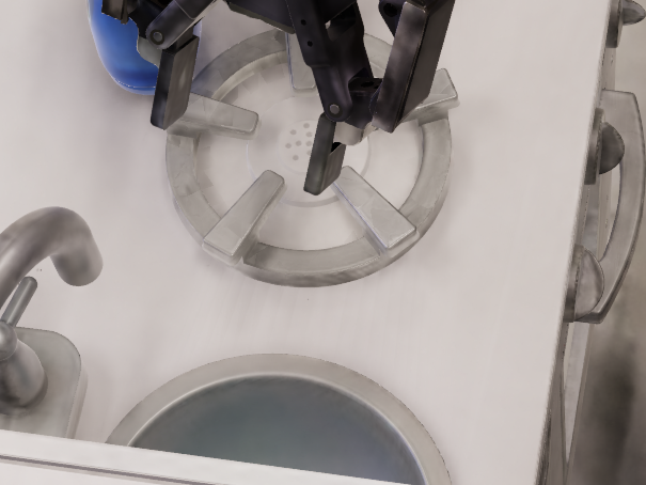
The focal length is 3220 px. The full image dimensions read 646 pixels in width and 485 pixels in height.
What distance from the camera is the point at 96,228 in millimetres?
1468

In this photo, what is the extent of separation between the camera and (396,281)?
1446 mm

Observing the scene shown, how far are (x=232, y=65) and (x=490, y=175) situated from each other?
13.1cm

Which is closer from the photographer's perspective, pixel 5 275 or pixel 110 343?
pixel 5 275

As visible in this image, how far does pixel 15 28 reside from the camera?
4.983ft

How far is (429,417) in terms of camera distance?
1.415 m

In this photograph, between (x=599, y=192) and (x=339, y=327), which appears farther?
(x=599, y=192)

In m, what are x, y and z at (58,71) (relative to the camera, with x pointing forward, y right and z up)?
(1.507, -0.124, 0.080)

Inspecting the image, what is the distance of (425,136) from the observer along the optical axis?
1.465 metres

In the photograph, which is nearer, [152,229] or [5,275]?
[5,275]

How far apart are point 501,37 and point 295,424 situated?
20.8 cm

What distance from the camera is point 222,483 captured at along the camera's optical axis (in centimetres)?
99.2

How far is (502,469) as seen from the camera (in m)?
1.401

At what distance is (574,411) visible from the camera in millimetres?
1770

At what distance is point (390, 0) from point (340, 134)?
0.225ft

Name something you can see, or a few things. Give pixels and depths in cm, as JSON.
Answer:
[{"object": "faucet handle", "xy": [3, 371], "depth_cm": 138.4}, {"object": "grey faucet", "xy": [75, 234], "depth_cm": 131.0}]

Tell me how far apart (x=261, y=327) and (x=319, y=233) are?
0.052m

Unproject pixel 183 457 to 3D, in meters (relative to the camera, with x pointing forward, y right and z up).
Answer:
(0.997, -0.043, -0.067)
